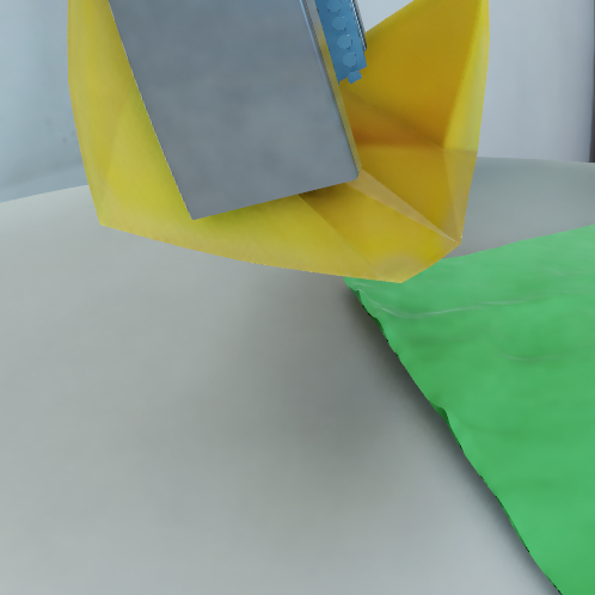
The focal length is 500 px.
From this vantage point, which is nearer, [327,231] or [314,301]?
[327,231]

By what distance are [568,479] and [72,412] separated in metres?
0.10

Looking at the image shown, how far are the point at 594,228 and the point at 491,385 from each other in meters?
0.10

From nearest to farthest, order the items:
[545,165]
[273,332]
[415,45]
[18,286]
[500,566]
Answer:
[500,566], [415,45], [273,332], [18,286], [545,165]

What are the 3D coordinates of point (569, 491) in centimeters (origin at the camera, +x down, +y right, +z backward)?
(3.3, 4.2, -6.9)

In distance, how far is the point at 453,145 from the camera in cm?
9.3

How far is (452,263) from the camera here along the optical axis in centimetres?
15.0

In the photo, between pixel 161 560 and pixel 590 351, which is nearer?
pixel 161 560

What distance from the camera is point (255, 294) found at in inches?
5.97

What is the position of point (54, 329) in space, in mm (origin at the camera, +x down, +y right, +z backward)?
(12, -74, -142)

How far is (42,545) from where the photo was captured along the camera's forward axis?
0.251 feet

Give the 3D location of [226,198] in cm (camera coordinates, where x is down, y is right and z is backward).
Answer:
(-1.2, -0.9, -6.4)

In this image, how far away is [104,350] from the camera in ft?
0.43

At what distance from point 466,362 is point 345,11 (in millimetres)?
79

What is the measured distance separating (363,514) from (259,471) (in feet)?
0.07

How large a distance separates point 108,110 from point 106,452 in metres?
0.07

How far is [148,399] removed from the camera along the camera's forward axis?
112 mm

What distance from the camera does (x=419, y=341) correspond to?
0.11m

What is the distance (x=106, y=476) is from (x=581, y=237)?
0.16 metres

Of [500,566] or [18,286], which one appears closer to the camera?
[500,566]

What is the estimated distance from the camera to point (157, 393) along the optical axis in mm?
114

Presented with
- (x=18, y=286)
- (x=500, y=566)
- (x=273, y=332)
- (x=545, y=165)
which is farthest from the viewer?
(x=545, y=165)

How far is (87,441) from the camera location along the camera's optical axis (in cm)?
10.1
